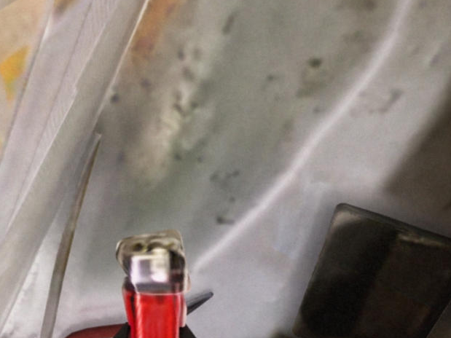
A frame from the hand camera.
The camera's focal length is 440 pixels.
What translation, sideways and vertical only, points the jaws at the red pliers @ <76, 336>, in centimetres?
Adjust 5.7 cm left and 7.6 cm down.
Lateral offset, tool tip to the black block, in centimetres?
For the black block: 11.2 cm right.
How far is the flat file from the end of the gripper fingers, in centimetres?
Approximately 12.1 cm.
